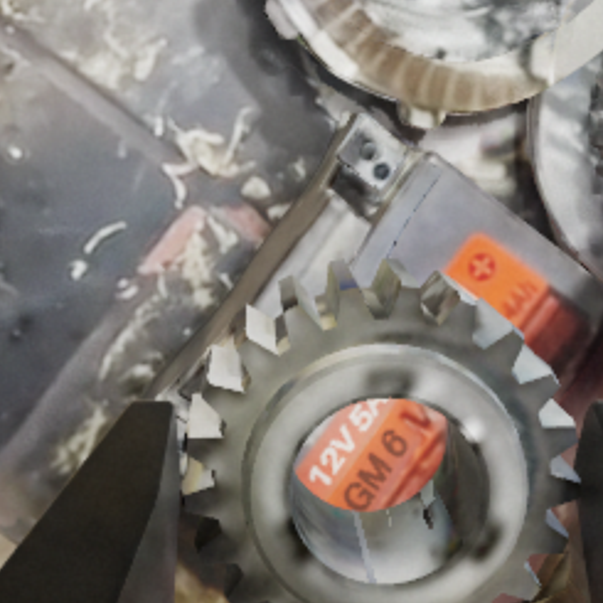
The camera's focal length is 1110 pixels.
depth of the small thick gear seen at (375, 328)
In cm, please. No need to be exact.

About 10 cm from the camera.

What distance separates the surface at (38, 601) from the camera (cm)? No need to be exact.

It's 8 cm away.

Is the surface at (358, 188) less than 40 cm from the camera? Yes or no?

yes

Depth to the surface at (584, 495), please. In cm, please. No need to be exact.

Looks like 10 cm.

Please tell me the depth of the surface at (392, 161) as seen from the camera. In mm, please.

I'd say 265 mm.

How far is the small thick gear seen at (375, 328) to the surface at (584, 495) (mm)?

I get 26 mm.

